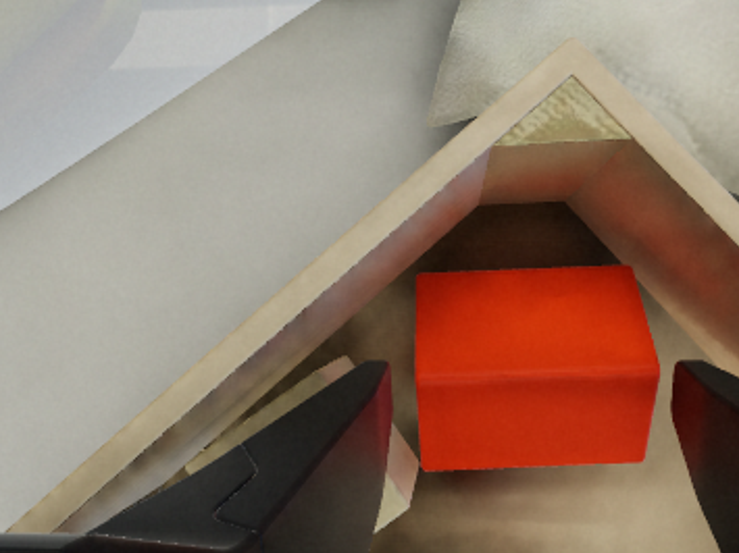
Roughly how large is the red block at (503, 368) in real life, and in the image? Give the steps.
Actual span ~ 4.0 cm
Opposite edges: (414, 372), (659, 362)
Apparent span = sqrt((659 - 414)**2 + (372 - 362)**2) = 245 px
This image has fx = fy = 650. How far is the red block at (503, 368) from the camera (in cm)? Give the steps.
Distance from the camera = focal length * actual span / apparent span = 650 * 4.0 / 245 = 10.6 cm
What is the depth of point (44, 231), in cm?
15.0
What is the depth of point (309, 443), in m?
0.074
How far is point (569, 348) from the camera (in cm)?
10.9
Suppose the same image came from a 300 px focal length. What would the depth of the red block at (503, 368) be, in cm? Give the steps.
Distance from the camera = focal length * actual span / apparent span = 300 * 4.0 / 245 = 4.9 cm
